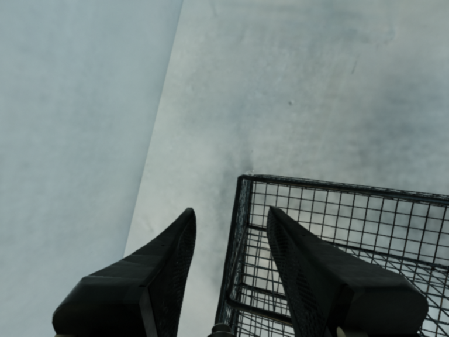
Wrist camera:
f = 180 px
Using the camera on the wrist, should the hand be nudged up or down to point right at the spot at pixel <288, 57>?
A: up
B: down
A
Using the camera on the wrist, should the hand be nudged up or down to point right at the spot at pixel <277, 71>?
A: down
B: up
B
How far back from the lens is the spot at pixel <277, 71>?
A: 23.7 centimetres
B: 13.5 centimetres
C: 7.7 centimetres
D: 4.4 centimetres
A
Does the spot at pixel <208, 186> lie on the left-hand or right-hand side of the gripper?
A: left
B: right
A
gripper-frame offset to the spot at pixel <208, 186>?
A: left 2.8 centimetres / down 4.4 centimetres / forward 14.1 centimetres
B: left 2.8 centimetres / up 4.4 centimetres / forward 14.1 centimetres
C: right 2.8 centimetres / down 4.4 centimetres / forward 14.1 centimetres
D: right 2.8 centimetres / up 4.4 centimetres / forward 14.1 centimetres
A
